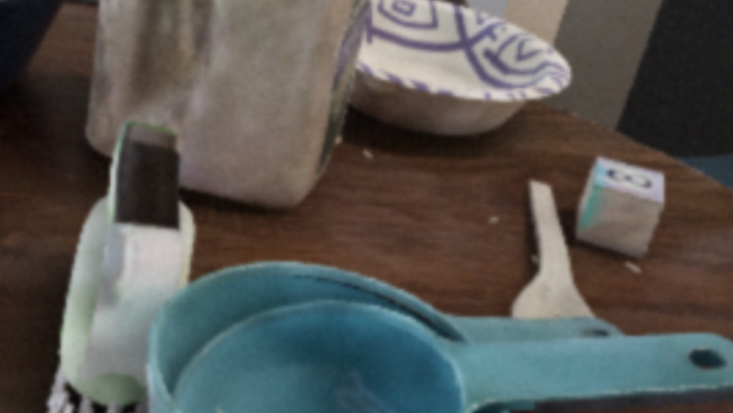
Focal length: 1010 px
farthest of the point at (552, 15) and the large jar at (252, 20): The point at (552, 15).
extra depth of the point at (241, 205) over the point at (475, 367): 0.157m.
estimated 3D distance, the point at (646, 163) to the large jar at (252, 20): 0.259m.
distance camera to the point at (230, 158): 0.417m.
